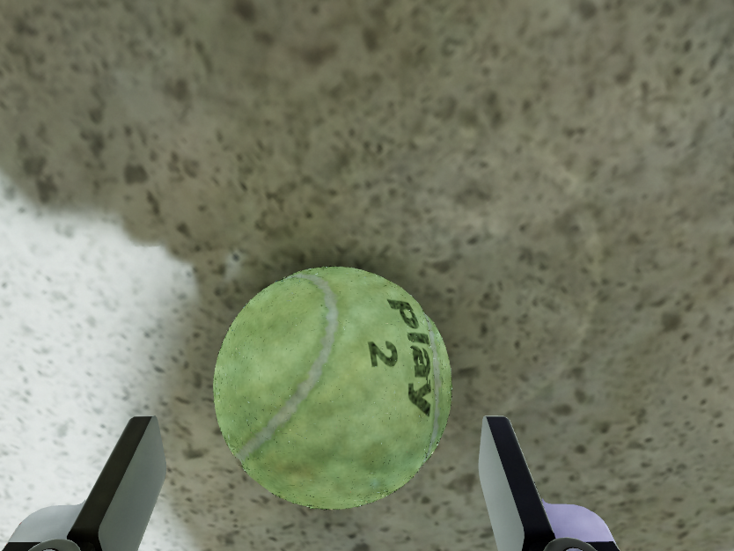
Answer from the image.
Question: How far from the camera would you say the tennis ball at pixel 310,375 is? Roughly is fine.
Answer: It's about 12 centimeters away.

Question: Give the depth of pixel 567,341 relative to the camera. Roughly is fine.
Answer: I'd say 19 centimeters.

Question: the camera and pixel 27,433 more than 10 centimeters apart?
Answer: yep

